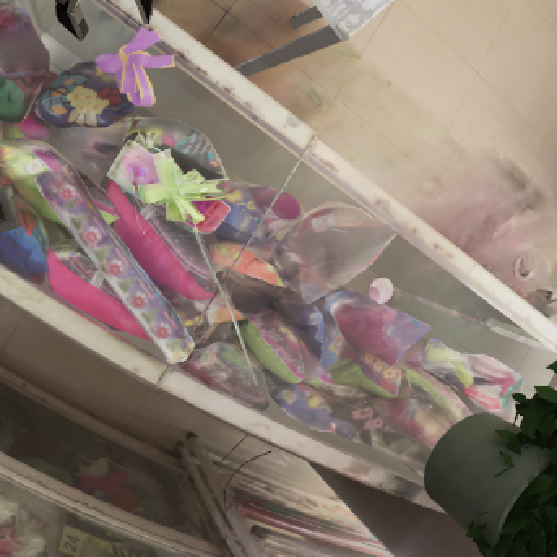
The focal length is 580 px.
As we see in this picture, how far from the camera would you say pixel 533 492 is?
2.774ft

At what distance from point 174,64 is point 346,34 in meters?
0.386

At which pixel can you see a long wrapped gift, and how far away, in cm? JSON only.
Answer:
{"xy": [98, 237], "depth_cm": 77.5}

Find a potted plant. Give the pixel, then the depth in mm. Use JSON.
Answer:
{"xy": [473, 466], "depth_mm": 955}

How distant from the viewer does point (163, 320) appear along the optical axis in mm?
829

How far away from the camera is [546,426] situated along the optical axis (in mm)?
886

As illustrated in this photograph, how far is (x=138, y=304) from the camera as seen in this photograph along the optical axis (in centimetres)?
81.3

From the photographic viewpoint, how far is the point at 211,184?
2.571 feet

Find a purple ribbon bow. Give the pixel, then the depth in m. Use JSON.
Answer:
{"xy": [130, 64], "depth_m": 0.740}

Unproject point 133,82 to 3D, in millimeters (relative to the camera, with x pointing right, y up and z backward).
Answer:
(-198, 261, -738)

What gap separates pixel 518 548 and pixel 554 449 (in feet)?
0.552

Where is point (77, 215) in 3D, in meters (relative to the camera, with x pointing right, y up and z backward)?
(-0.274, 0.079, -0.759)

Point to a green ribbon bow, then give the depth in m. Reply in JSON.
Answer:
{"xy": [174, 184], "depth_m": 0.755}

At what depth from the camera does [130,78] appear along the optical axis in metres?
0.736

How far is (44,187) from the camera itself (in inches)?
28.97

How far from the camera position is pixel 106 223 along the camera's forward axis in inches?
30.72
